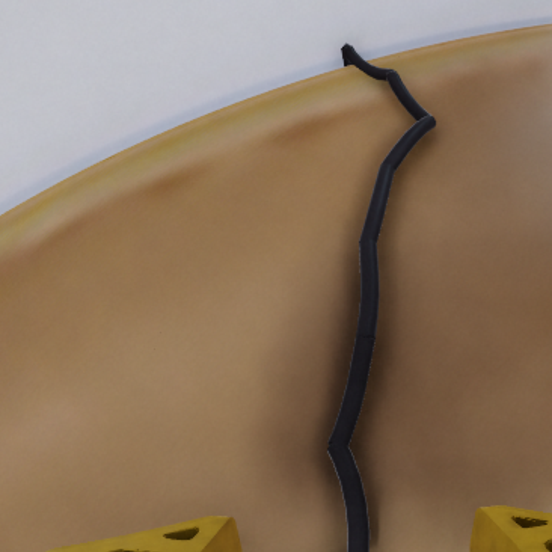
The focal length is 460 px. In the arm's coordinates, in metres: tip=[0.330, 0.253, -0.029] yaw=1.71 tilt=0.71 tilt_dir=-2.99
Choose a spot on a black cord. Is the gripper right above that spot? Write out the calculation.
Black cord: pixel (347, 466)
Where the gripper would land: (356, 526)
Error right in the image ≈ -0.003 m
Error up in the image ≈ 0.018 m
Image right, in the arm's axes = (cos(yaw), sin(yaw)) = (cos(1.71), sin(1.71)) = (-0.139, 0.990)
Image up, in the arm's axes = (-sin(yaw), cos(yaw)) = (-0.990, -0.139)
Move = error right × image right + error up × image up = -0.003 × (-0.139, 0.990) + 0.018 × (-0.990, -0.139) = (-0.017, -0.005) m
Goal = tip + move = (0.330, 0.253) + (-0.017, -0.005) = (0.313, 0.248) m
Distance to move = √((-0.017)² + (-0.005)²) = 0.018 m
Lined up (within 0.02 m)? 0.018 < 0.02, so yes
